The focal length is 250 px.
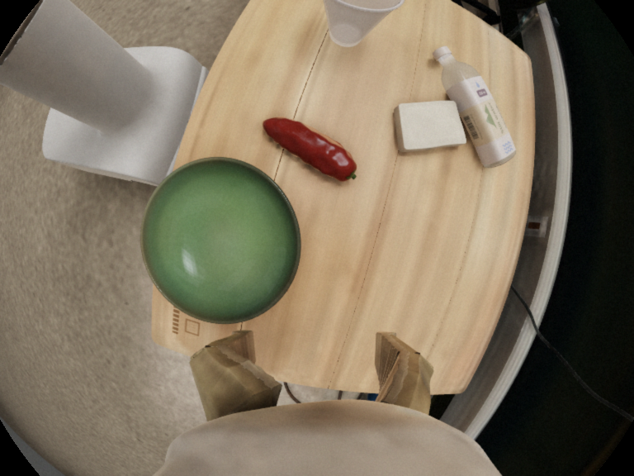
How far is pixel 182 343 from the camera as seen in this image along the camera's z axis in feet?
1.110

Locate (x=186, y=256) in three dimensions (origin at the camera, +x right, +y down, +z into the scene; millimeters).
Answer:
(-178, 25, 310)

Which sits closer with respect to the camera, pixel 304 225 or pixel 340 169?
pixel 340 169

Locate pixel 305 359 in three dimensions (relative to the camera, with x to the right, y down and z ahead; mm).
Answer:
(-19, 189, 360)

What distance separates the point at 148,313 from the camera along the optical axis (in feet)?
2.523

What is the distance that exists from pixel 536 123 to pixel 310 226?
74.2 cm

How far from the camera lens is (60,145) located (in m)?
0.403

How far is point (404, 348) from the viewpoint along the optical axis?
0.127 metres

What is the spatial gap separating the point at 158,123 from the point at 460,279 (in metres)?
0.700

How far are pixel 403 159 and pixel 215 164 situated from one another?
25.5 cm

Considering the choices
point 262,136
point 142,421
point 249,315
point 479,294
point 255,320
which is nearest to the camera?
point 249,315

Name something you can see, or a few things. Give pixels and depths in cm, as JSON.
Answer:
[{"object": "red pepper", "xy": [309, 146], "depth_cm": 29.2}, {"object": "white bottle", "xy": [492, 143], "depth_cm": 30.1}, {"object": "green bowl", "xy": [227, 231], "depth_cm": 31.8}, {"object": "white sponge", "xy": [442, 130], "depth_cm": 31.7}]

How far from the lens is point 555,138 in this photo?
41.4 cm

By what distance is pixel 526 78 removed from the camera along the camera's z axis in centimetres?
34.3

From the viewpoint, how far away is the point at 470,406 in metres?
0.507

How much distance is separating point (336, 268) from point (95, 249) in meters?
0.973

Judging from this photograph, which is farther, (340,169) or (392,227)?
(392,227)

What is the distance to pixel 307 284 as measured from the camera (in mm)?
346
